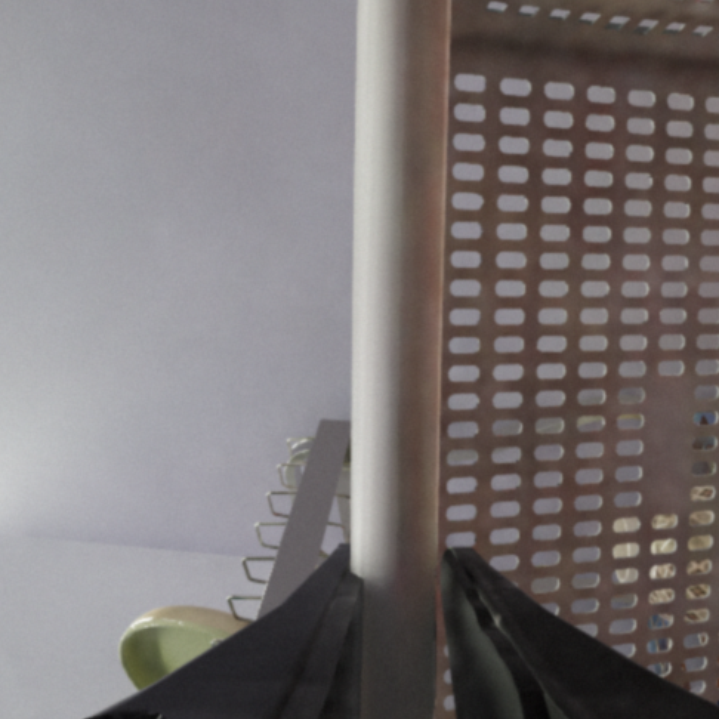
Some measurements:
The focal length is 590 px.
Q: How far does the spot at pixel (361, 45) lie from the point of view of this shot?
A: about 0.08 metres
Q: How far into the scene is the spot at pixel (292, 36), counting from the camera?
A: about 0.38 metres
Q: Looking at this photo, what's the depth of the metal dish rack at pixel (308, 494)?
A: about 0.46 metres
